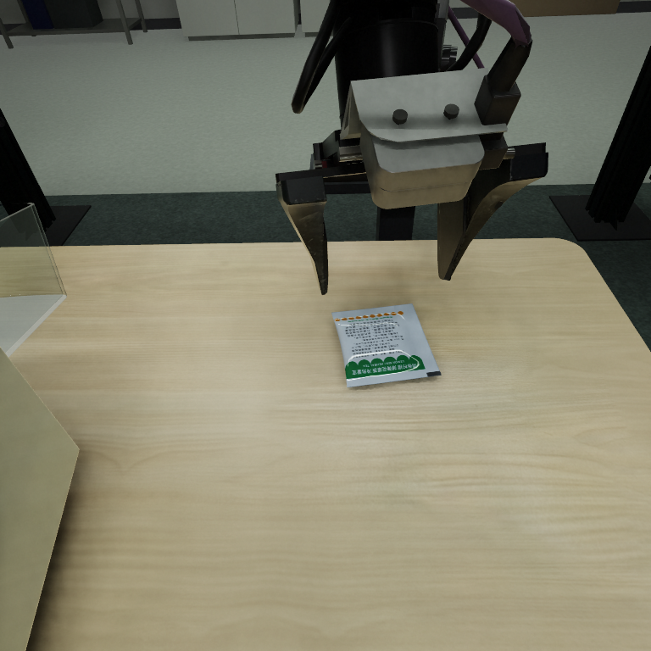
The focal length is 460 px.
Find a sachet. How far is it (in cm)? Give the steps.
Position in the image: (404, 343)
Edges: (341, 349), (426, 338)
Size in the image = √((426 - 341)² + (349 - 338)²) = 86 px
Real size ≈ 6.7 cm
Distance from the camera = focal length × real size / size in the image = 460 × 6.7 / 86 = 35.8 cm
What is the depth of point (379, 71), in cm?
23.6
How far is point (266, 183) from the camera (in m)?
1.969
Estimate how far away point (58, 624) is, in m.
0.233
